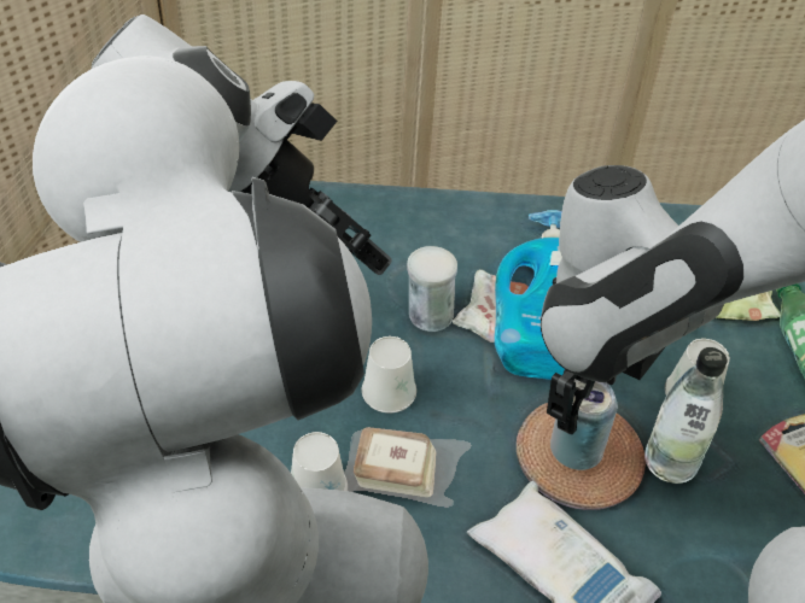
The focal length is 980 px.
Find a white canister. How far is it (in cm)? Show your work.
Position in the image: (437, 311)
Opposite edges: (409, 303), (453, 303)
Span in pixels = 453 − 409 = 44 px
Physical span ≈ 6.2 cm
Distance = focal length × physical span ÷ span in pixels = 980 × 6.2 ÷ 44 = 138.1 cm
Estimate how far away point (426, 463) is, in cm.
118.1
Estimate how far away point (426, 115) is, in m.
2.07
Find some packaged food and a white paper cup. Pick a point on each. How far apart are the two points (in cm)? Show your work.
Packaged food: pixel (404, 464), depth ≈ 117.0 cm
White paper cup: pixel (392, 388), depth ≈ 123.7 cm
Difference in the image plane ≈ 8.3 cm
Depth difference = 123.7 − 117.0 = 6.7 cm
Total distance = √(difference in the image plane² + depth difference²) = √(8.3² + 6.7²) = 10.7 cm
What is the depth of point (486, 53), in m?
1.98
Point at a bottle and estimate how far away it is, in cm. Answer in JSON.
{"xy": [671, 449], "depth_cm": 115.2}
